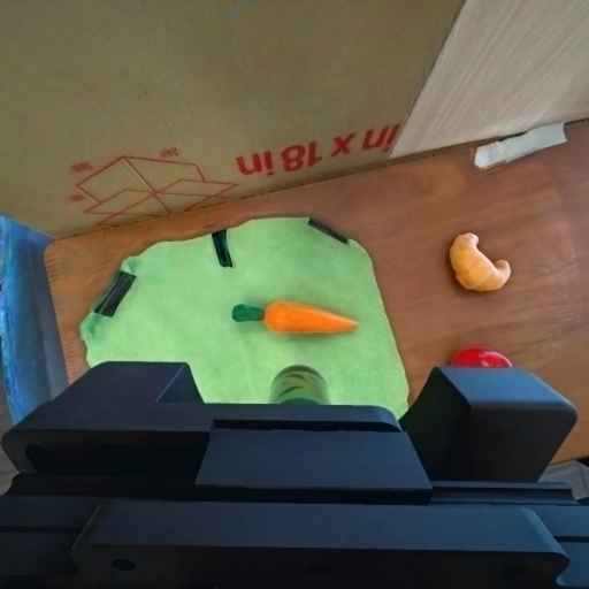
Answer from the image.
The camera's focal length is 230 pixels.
distance the croissant near (481, 270) and the white strip near (490, 153)
I need it in inches. Answer in JSON.

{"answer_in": 5.4}

Tell me the distance from the camera to the white strip near (490, 153). I need it in inches. Answer in JSON.

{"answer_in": 10.0}

What is the distance between the camera and the carrot near (280, 318) in inches? Answer in JSON.

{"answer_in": 8.2}

What's nearer the camera in this picture, the spot at pixel (244, 75) or the spot at pixel (209, 289)? Answer in JSON.

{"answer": "spot at pixel (244, 75)"}

Estimate depth: the croissant near (481, 270). I need it in inches. Answer in JSON.

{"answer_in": 8.7}

By what amount is the spot at pixel (214, 266) deeper than the spot at pixel (226, 165) in inches? Answer in JSON.

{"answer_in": 1.4}

Which one is closer up, the spot at pixel (459, 183) or the spot at pixel (541, 66)? Answer in JSON.

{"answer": "spot at pixel (541, 66)"}

how far between the spot at pixel (226, 165) and the carrot near (280, 318)
I need it in inches. Answer in JSON.

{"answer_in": 5.6}

